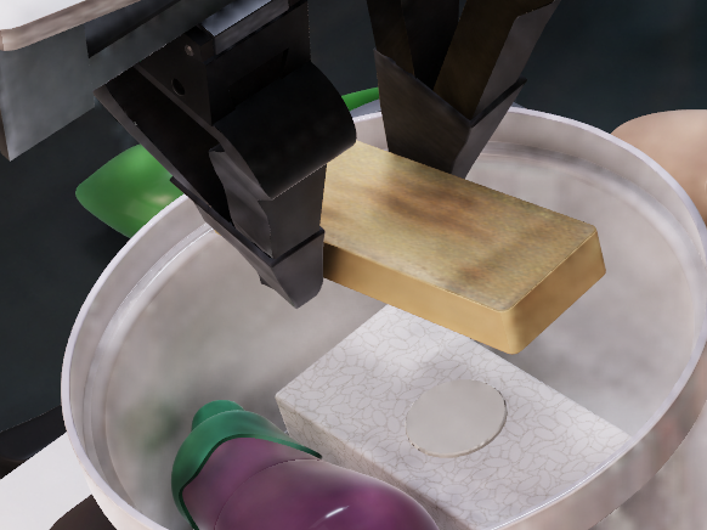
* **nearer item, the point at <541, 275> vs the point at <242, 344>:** the point at <541, 275>
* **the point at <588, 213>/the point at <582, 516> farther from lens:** the point at <588, 213>
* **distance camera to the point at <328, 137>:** 16 inches
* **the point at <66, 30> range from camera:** 14 inches
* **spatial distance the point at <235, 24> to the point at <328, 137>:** 1 inch
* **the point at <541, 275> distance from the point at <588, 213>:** 2 inches
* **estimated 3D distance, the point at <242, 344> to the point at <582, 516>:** 4 inches
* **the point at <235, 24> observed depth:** 15 inches
